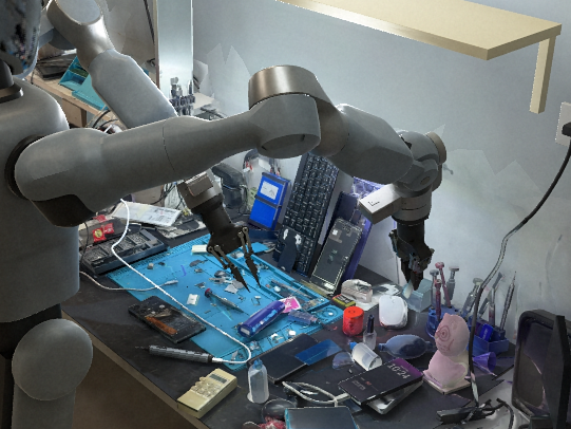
Need to know if the spot at 50,179 is further from the camera than the black keyboard located at 321,181.
=> no
what depth is the spot at 203,341 at
(Unit: m) Leave out the unit.
=> 1.82
Is the open black phone located at 151,314 nearer than 1 m to the camera or not?
=> no
Find which of the spot at 528,313 and the black phone panel located at 325,275 lies farther from the camera.
=> black phone panel located at 325,275
Tell me which of the spot at 240,181 and the spot at 72,247 is more distant from the lens.
=> spot at 240,181
how about the spot at 536,392, is it farther than 0.8 m from the camera
=> yes
